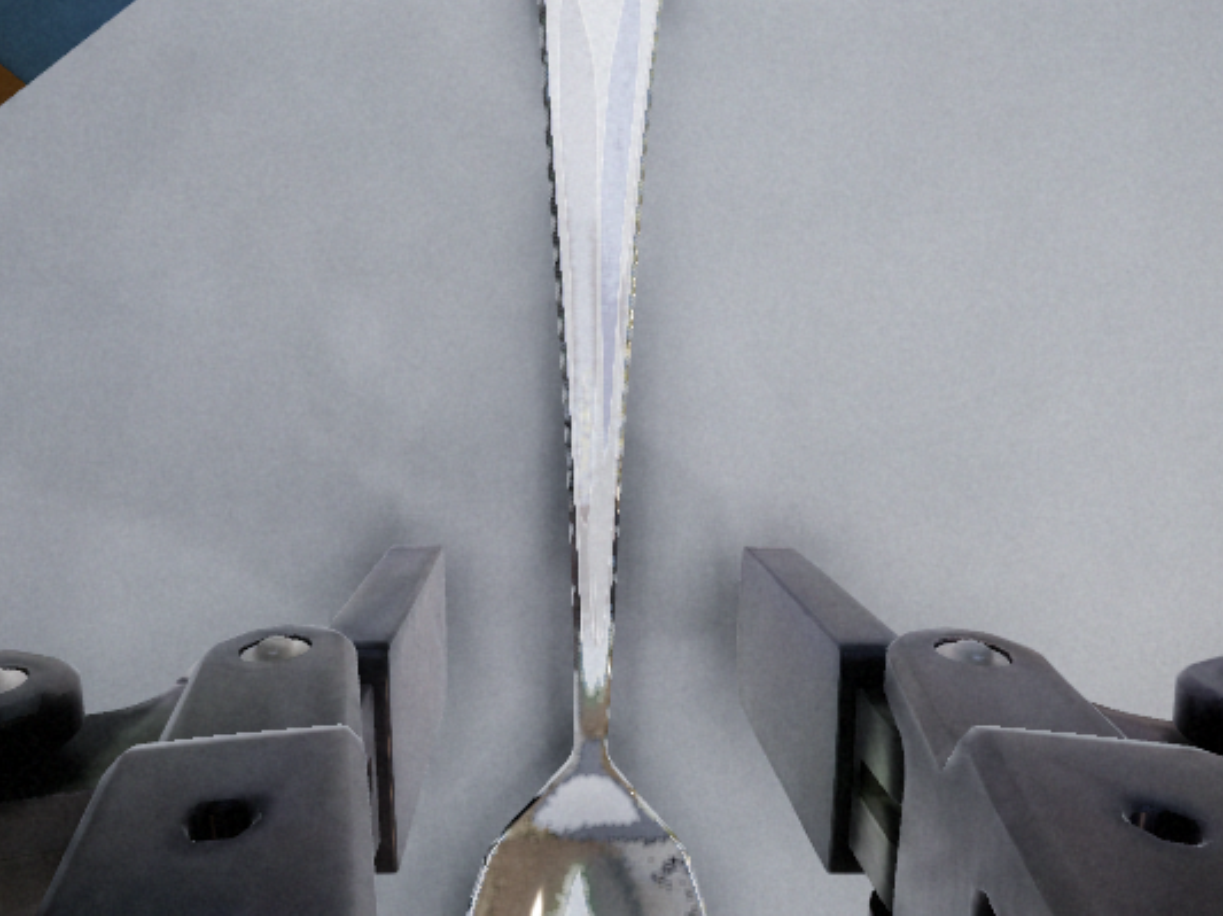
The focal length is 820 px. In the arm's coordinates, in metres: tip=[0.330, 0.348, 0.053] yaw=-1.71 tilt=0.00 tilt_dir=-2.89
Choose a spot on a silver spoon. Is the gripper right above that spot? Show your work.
Silver spoon: at (561, 868)
Where the gripper would land: (588, 600)
Gap right in the picture ~ -0.003 m
Gap up in the picture ~ -0.041 m
Picture right, in the arm's axes = (cos(yaw), sin(yaw)) = (cos(-1.71), sin(-1.71)) = (-0.139, -0.990)
Picture up, in the arm's axes = (-sin(yaw), cos(yaw)) = (0.990, -0.139)
Move = gap right * picture right + gap up * picture up = -0.003 * (-0.139, -0.990) + (-0.041) * (0.990, -0.139) = (-0.040, 0.009) m
Goal = tip + move = (0.330, 0.348) + (-0.040, 0.009) = (0.290, 0.357) m
Length of the move = sqrt((-0.040)**2 + 0.009**2) = 0.041 m
Lined up (within 0.02 m)? 0.041 >= 0.02, so no
